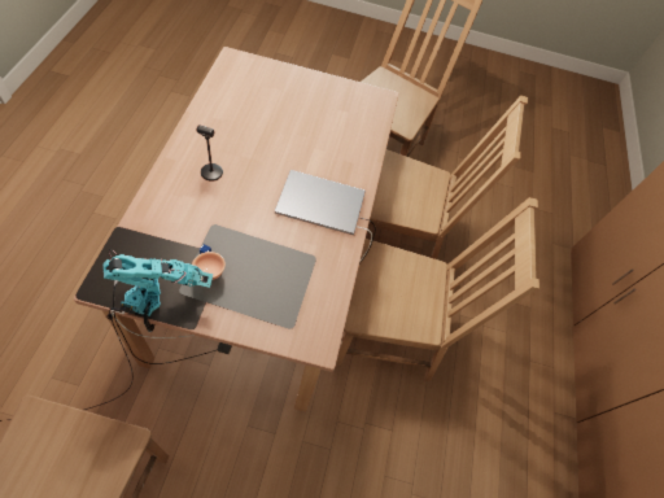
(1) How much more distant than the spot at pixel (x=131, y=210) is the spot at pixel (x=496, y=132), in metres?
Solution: Along the viewing axis, the spot at pixel (x=496, y=132) lies beyond the spot at pixel (x=131, y=210) by 0.38 meters.
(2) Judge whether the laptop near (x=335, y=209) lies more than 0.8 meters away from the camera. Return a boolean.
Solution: true
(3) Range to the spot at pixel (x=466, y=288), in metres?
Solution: In camera coordinates, the spot at pixel (x=466, y=288) has a depth of 1.90 meters.
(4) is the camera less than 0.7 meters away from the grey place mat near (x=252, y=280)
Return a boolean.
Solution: false
